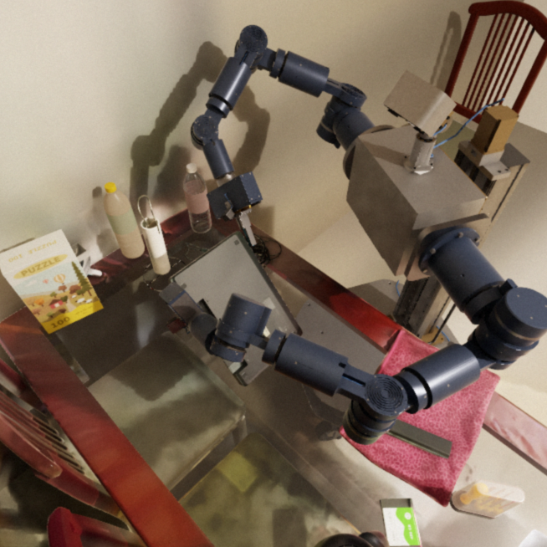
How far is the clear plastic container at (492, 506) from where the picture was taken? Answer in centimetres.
84.9

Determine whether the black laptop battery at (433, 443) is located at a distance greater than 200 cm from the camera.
Nope

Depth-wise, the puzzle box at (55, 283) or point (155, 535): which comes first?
point (155, 535)

